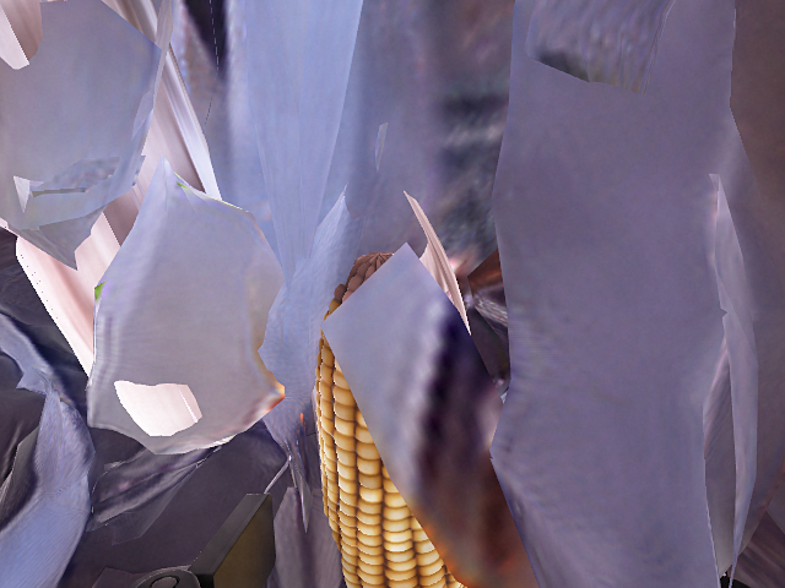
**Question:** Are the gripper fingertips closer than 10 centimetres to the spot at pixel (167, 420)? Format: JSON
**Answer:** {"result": true}

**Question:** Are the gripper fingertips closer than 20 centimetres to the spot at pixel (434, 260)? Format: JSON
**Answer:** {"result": true}

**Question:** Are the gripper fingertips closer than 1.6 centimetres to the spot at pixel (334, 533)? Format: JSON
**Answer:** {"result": false}

